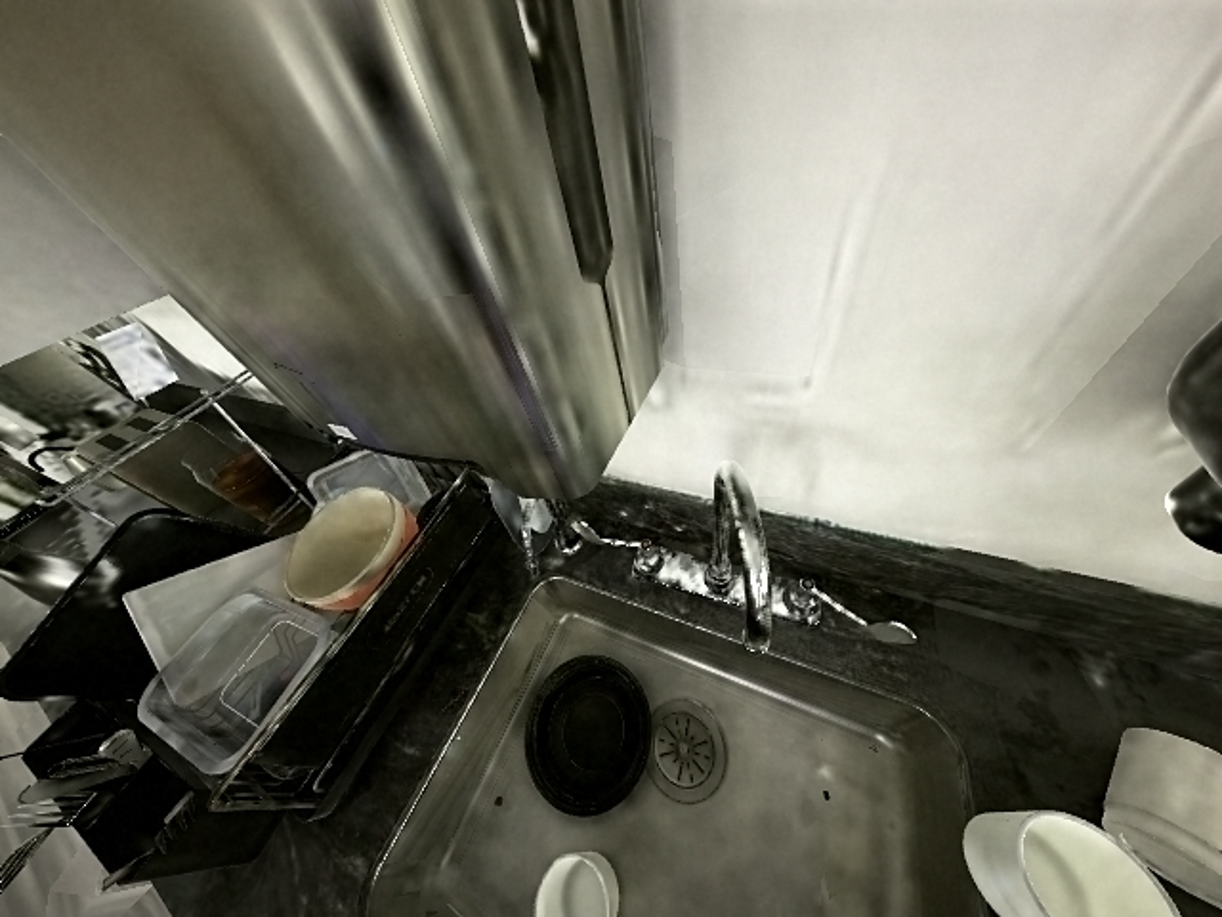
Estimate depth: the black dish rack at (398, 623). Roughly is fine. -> about 0.46 m
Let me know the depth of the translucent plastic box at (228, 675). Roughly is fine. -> about 0.45 m
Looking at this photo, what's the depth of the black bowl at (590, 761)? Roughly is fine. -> about 0.52 m
